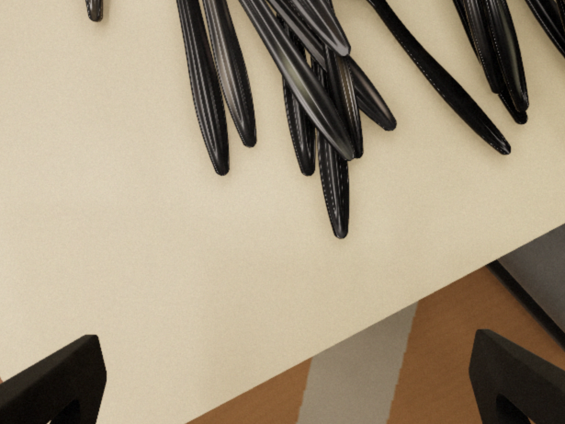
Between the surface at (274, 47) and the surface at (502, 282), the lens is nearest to the surface at (274, 47).
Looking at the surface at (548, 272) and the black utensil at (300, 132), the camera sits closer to the black utensil at (300, 132).
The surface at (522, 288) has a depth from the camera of 33.0 inches.
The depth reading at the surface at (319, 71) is 7.8 inches.
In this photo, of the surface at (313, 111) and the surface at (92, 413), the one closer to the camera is the surface at (92, 413).
